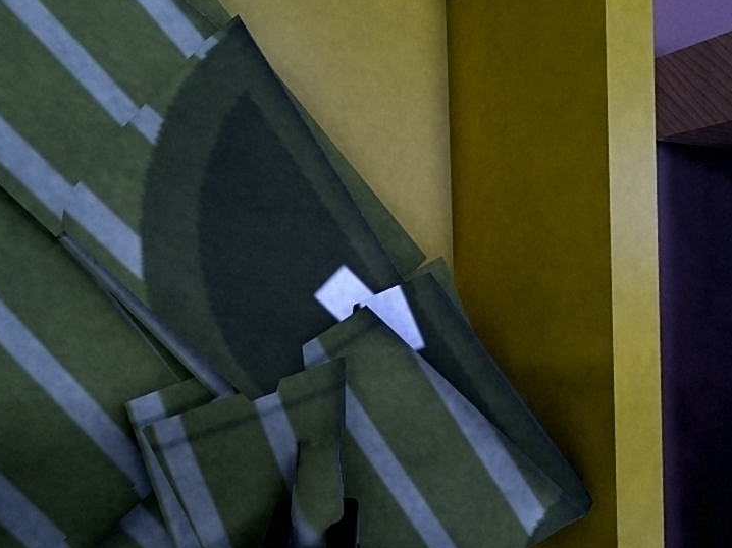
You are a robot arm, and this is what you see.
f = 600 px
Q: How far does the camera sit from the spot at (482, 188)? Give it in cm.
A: about 21 cm
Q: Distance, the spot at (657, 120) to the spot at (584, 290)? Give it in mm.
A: about 167 mm
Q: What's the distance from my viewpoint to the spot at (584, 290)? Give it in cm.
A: about 17 cm
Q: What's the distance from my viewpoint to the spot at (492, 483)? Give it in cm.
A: about 16 cm
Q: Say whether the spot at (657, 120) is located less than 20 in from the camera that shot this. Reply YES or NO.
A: YES
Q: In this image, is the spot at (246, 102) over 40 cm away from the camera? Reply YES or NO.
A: NO
